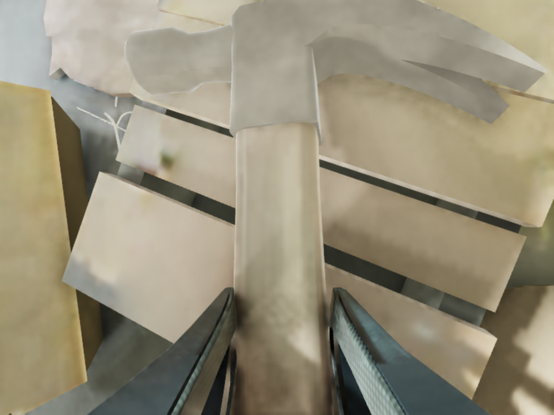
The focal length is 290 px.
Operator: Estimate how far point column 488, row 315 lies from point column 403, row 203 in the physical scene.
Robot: approx 0.097 metres
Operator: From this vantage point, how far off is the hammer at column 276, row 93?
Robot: I'd estimate 0.098 metres.
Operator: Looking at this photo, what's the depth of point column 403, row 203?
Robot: Somewhere near 0.140 metres.
